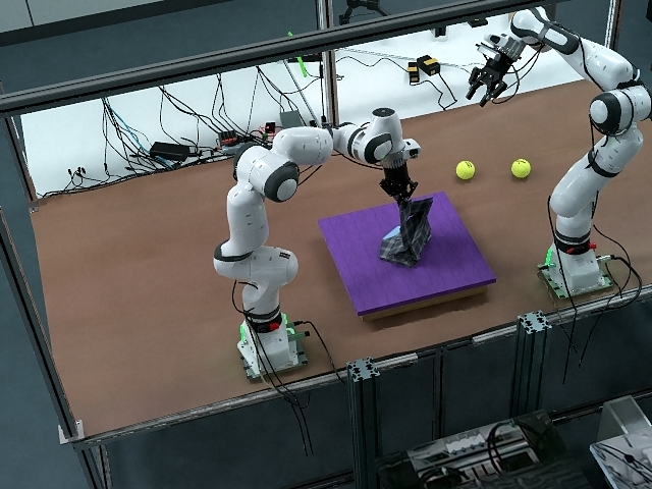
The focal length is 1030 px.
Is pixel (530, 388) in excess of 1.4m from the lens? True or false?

True.

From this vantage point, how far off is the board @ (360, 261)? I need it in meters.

3.48

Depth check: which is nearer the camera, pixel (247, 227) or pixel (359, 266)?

pixel (247, 227)

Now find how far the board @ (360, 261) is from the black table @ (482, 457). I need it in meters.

0.76

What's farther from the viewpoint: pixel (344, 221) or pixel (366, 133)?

pixel (344, 221)

